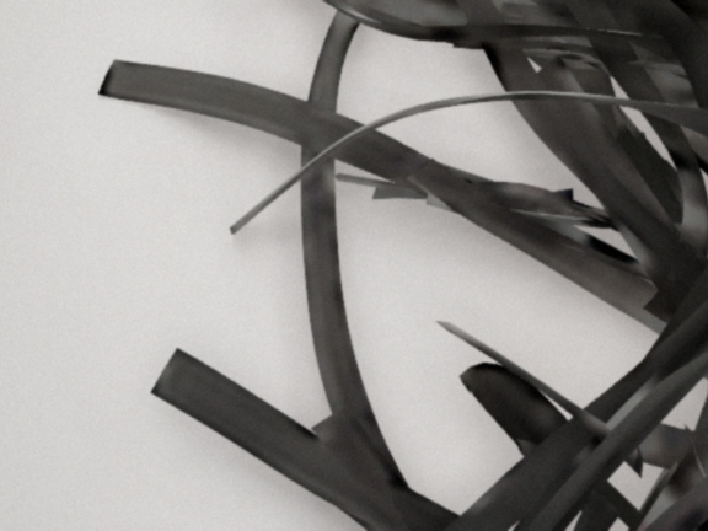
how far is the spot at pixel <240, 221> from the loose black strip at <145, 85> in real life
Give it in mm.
38 mm.

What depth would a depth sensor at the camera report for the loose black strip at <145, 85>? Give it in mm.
618 mm.

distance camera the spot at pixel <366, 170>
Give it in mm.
595 mm.

